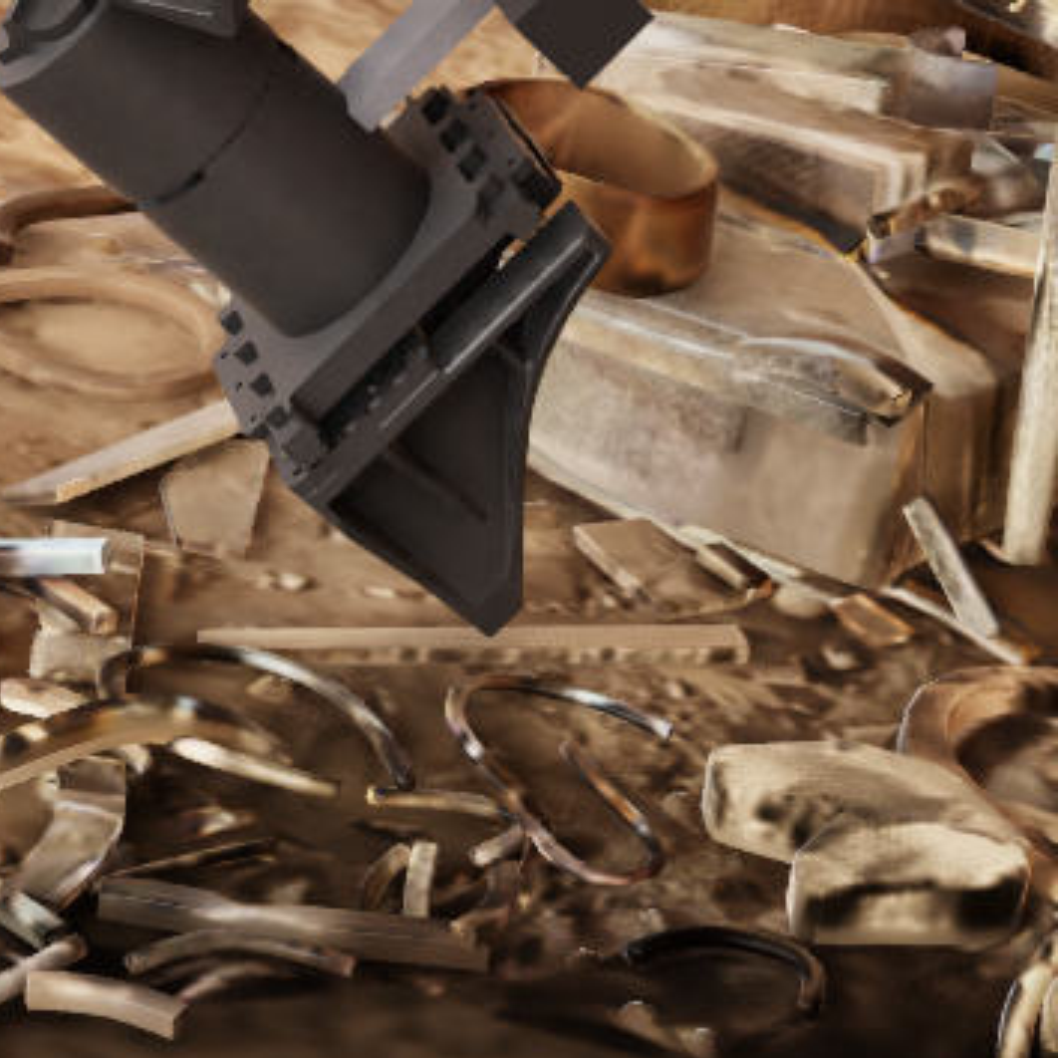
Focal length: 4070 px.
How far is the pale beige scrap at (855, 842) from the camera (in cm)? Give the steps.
True size ≈ 7.4 cm
Endpoints: (727, 842), (1031, 842)
Apparent size = 1031 - 727 = 304 px
Distance from the camera = focal length * true size / apparent size = 4070 * 7.4 / 304 = 99.1 cm
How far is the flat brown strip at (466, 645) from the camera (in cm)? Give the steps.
True size ≈ 13.8 cm
Endpoints: (248, 647), (749, 643)
Apparent size = sqrt((749 - 248)^2 + (647 - 643)^2) = 501 px
Distance from the camera = focal length * true size / apparent size = 4070 * 13.8 / 501 = 112.1 cm
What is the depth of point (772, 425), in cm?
113.9
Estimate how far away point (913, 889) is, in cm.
96.5
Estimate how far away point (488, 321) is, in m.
1.016
